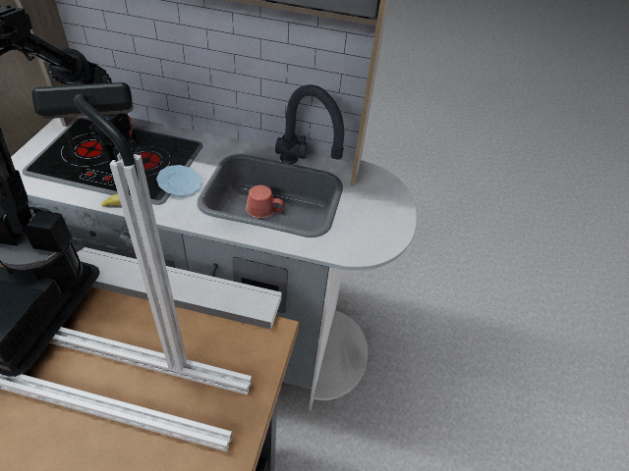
Prompt: What's the z-distance of the spot at pixel <453, 239> from the camera? (in m) No need to be exact. Number only.
Response: 1.7

Prompt: Is the spot at pixel <551, 417> more in the foreground than the spot at pixel <148, 101>?
Response: no

Prompt: Is it the spot at pixel <547, 356> or the red cup at <266, 206> that's closer to the camera?
Response: red cup at <266, 206>

